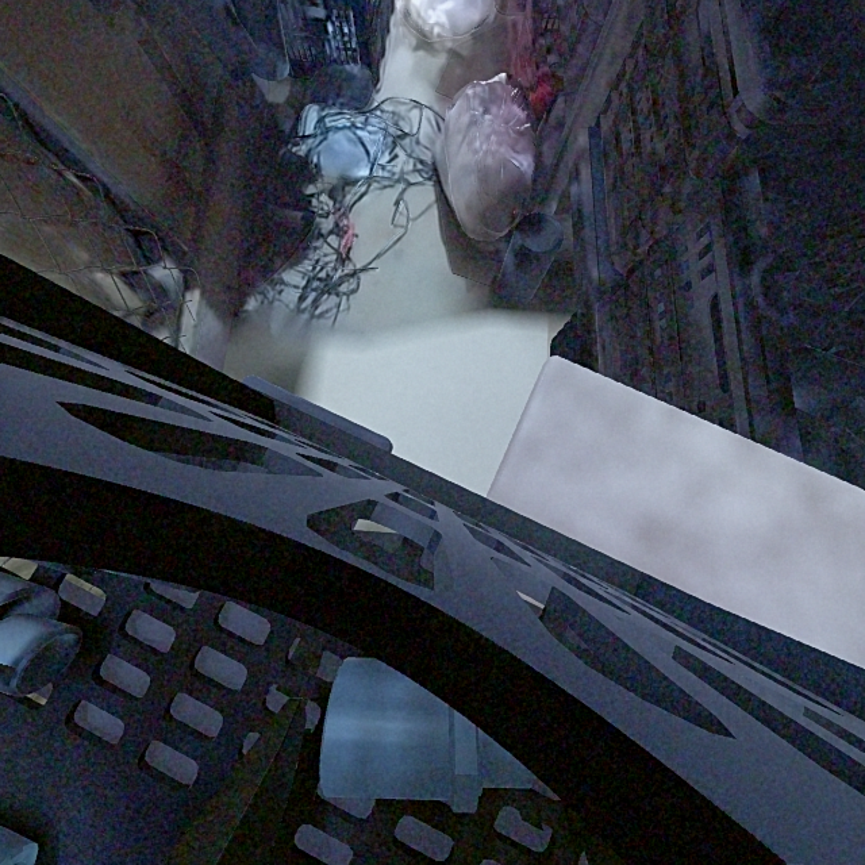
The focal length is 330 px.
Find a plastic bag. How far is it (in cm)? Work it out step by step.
Position in the image: (487, 188)
Edges: (446, 160), (536, 154)
Span in the image = √((536 - 446)² + (160 - 154)²) = 90 px
Actual span ≈ 19.0 cm
Distance = focal length · actual span / span in the image = 330 · 19.0 / 90 = 69.7 cm
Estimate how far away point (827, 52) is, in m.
0.258
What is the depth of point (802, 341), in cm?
29.9
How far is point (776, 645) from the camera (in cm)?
7.2
